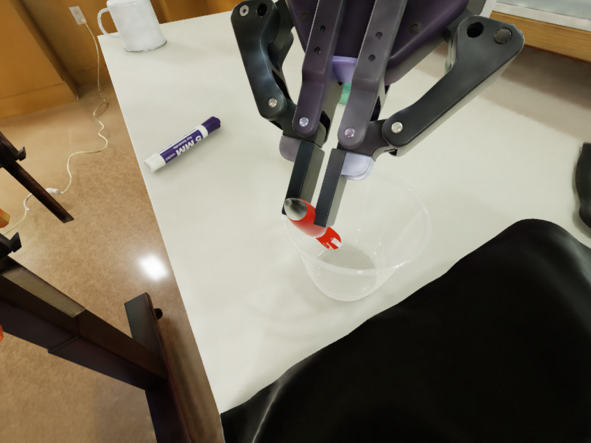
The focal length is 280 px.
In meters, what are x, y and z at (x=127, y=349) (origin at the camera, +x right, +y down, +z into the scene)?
(-0.382, 0.291, 0.650)

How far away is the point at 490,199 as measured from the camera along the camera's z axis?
0.937 ft

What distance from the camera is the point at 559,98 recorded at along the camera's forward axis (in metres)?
0.411

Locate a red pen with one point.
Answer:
(328, 239)

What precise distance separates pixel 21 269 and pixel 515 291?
1.445 ft

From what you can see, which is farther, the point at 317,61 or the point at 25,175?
the point at 25,175

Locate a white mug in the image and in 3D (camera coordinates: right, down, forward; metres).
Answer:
(144, 27), at (-0.330, -0.425, 0.623)

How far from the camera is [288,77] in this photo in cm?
51.6

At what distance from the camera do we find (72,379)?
3.032 feet

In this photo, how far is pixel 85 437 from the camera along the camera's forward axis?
81.9cm

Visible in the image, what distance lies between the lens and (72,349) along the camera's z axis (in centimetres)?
51.2

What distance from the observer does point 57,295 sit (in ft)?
1.145

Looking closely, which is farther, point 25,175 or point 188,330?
point 188,330

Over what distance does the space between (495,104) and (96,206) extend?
1.688m

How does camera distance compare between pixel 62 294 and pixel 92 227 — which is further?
pixel 92 227

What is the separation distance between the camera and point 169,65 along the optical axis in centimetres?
58.7

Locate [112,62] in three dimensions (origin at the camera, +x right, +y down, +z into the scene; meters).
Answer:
(-0.393, -0.343, 0.615)

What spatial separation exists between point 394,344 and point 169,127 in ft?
1.385

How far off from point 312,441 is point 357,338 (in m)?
0.046
